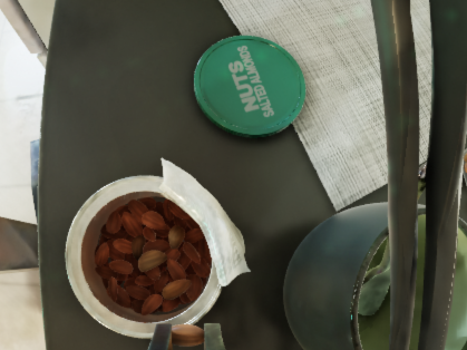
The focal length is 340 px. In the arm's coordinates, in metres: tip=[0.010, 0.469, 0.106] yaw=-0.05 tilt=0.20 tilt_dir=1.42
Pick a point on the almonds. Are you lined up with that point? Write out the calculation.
Almonds: pixel (119, 250)
Where the gripper would land: (185, 312)
Gap right in the picture ~ -0.041 m
Gap up in the picture ~ 0.043 m
Picture right, in the arm's axes = (cos(yaw), sin(yaw)) = (cos(-0.05), sin(-0.05)) = (0.999, -0.050)
Picture up, in the arm's axes = (-sin(yaw), cos(yaw)) = (0.050, 0.999)
Move = gap right * picture right + gap up * picture up = -0.041 * (0.999, -0.050) + 0.043 * (0.050, 0.999) = (-0.039, 0.045) m
Goal = tip + move = (0.010, 0.469) + (-0.039, 0.045) = (-0.029, 0.514) m
Distance to move = sqrt((-0.039)**2 + 0.045**2) = 0.060 m
Lined up (within 0.02 m)? 0.060 >= 0.02, so no
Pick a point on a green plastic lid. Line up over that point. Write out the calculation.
Green plastic lid: pixel (230, 86)
Where the gripper would land: (185, 312)
Gap right in the picture ~ 0.033 m
Gap up in the picture ~ 0.164 m
Picture right, in the arm's axes = (cos(yaw), sin(yaw)) = (cos(-0.05), sin(-0.05)) = (0.999, -0.050)
Picture up, in the arm's axes = (-sin(yaw), cos(yaw)) = (0.050, 0.999)
Move = gap right * picture right + gap up * picture up = 0.033 * (0.999, -0.050) + 0.164 * (0.050, 0.999) = (0.041, 0.162) m
Goal = tip + move = (0.010, 0.469) + (0.041, 0.162) = (0.051, 0.631) m
Distance to move = sqrt(0.041**2 + 0.162**2) = 0.167 m
Lined up before the move (within 0.02 m)? 0.167 >= 0.02, so no
